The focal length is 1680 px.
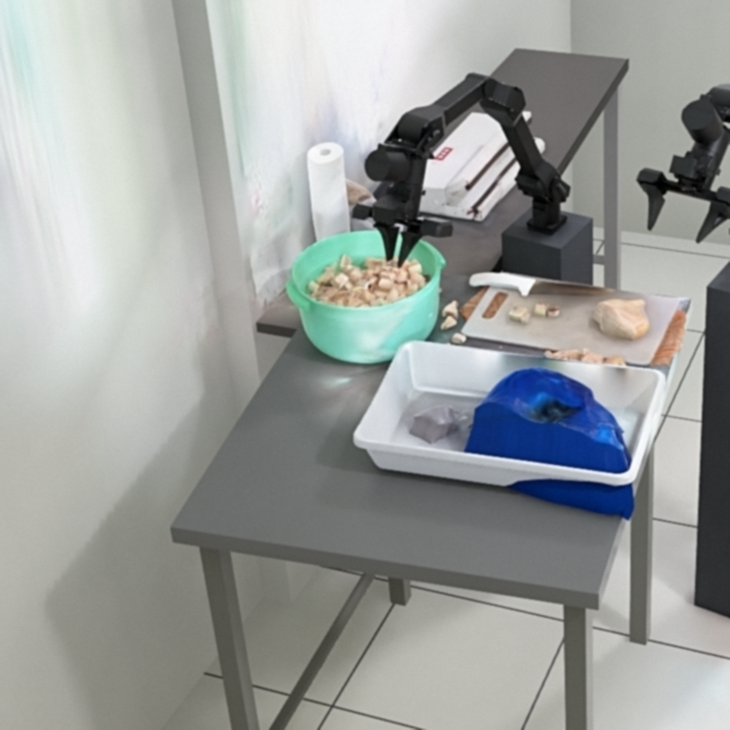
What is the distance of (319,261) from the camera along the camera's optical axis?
3252 mm

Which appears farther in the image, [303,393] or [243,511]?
[303,393]

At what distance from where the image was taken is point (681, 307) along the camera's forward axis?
3216 millimetres

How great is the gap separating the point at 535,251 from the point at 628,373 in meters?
0.597

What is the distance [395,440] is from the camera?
2935mm

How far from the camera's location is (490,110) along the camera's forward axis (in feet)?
10.597

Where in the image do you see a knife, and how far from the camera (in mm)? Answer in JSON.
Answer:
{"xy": [517, 282], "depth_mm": 3302}

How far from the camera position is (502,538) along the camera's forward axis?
270.3cm

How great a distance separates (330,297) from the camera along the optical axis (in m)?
3.171

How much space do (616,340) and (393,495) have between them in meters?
0.586

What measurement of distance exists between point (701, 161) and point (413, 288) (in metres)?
0.610

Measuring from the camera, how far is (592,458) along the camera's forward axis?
2.730 metres

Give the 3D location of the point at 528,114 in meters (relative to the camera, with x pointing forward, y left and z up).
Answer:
(3.873, -0.377, 0.576)

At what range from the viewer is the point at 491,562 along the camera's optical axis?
265.8 centimetres

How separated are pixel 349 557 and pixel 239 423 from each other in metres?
0.428

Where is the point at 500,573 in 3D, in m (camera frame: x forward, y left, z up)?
(2.634, -0.212, -0.327)

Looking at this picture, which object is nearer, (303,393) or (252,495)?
(252,495)

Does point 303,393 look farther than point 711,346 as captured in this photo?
No

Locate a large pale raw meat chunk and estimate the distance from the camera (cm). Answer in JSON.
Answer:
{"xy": [636, 322], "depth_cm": 312.5}

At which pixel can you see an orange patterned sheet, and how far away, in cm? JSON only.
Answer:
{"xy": [670, 350], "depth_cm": 309.4}
